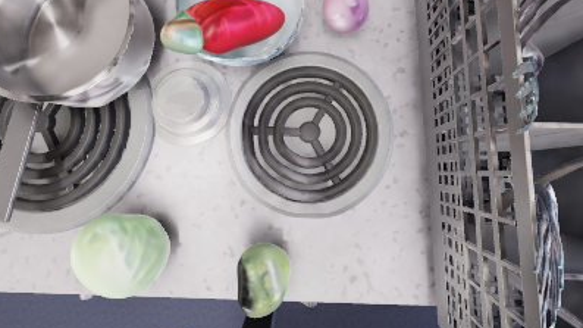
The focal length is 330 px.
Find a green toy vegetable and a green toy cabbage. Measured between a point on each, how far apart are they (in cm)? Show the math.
Green toy vegetable: at (268, 284), depth ≈ 19.6 cm
Green toy cabbage: at (113, 250), depth ≈ 18.3 cm
Offset in the image plane ≈ 8.9 cm
Depth offset = 19.6 - 18.3 = 1.3 cm
Straight-line distance = √(offset in the image plane² + depth offset²) = √(8.9² + 1.3²) = 9.0 cm
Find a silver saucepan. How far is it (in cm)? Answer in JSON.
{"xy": [85, 53], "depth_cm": 23.8}
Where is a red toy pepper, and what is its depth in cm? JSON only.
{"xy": [191, 27], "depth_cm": 19.2}
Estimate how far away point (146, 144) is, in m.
0.24
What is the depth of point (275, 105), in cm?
23.3
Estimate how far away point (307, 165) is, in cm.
22.5
